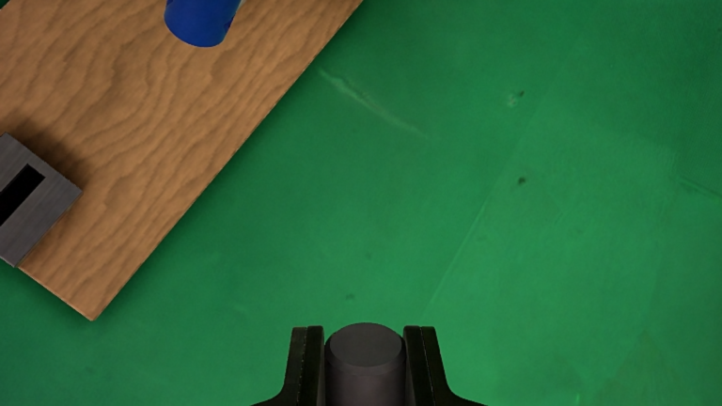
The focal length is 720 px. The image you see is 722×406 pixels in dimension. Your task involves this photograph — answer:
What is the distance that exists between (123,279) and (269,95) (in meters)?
0.090

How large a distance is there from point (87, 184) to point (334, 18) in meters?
0.118

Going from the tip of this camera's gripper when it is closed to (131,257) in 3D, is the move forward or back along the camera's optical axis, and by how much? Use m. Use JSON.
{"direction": "forward", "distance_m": 0.134}

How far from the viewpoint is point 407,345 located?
0.118 metres

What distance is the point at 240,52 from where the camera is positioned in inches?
11.17

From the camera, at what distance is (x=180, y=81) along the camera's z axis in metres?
0.275

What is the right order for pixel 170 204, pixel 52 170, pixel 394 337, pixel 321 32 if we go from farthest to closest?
pixel 321 32 → pixel 170 204 → pixel 52 170 → pixel 394 337

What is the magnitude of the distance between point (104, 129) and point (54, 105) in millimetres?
19

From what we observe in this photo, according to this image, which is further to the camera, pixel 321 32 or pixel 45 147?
pixel 321 32

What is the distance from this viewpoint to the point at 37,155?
25.7 cm

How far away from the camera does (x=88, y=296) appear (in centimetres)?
25.9

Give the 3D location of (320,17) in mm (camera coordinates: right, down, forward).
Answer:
(-17, -76, 296)

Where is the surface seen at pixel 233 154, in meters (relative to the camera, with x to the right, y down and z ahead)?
(-0.050, -0.019, 0.281)

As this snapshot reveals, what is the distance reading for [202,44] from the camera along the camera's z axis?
0.623 feet

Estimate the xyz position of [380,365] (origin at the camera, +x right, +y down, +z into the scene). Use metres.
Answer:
(0.003, 0.026, 0.115)

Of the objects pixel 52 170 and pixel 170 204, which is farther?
pixel 170 204

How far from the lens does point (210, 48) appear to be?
280mm

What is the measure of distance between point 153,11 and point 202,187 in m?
0.070

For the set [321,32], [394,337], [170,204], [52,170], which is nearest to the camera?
[394,337]

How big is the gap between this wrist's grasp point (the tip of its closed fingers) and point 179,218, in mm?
159

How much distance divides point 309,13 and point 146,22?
0.213 ft

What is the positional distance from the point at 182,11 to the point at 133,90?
0.315 feet

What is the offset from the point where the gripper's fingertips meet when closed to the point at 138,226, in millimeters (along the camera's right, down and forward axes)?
(-83, -22, 136)

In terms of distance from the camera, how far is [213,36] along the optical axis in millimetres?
189

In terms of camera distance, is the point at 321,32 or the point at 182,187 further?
the point at 321,32

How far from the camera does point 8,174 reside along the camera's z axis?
0.244 m
